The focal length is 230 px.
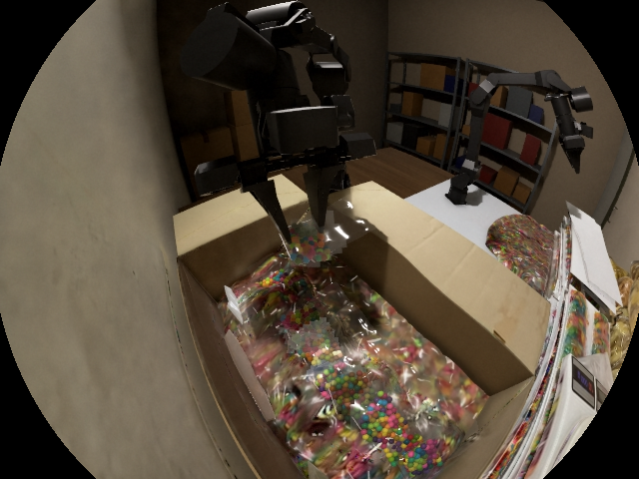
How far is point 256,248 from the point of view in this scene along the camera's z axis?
0.375 meters

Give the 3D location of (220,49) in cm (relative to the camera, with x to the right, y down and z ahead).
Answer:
(-6.7, -12.8, 10.3)

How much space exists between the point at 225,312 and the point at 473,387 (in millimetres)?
410

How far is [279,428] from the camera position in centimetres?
20.1

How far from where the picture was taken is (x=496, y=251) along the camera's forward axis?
1.602ft

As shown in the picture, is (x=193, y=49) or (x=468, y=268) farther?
(x=468, y=268)

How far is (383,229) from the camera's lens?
0.325 m

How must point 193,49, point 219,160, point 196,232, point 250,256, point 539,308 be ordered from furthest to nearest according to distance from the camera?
point 250,256 > point 196,232 > point 539,308 > point 219,160 > point 193,49

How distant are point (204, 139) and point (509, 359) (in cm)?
213.0

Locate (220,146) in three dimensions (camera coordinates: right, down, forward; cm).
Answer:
(-87.6, -82.3, 174.3)

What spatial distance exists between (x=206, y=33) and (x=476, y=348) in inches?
16.27

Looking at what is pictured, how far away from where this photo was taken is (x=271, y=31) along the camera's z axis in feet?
0.445

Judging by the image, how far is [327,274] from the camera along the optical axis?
373 millimetres

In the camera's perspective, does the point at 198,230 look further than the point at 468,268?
Yes

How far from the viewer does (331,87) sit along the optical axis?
0.386 metres

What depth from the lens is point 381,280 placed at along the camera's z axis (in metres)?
0.341

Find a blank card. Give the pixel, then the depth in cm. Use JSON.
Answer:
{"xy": [571, 211], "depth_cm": 39.7}

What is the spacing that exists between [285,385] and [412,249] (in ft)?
0.813
